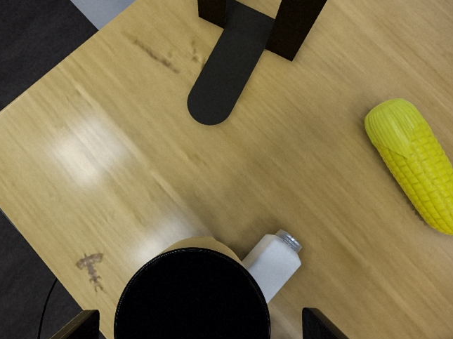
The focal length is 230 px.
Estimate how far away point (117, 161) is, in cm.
24.6
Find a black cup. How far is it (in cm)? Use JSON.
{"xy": [187, 286], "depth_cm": 21.8}
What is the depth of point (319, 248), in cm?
23.7
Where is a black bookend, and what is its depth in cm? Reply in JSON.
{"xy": [286, 34], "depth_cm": 22.2}
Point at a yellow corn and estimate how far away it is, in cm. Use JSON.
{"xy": [428, 181], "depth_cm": 20.6}
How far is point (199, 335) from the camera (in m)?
0.16
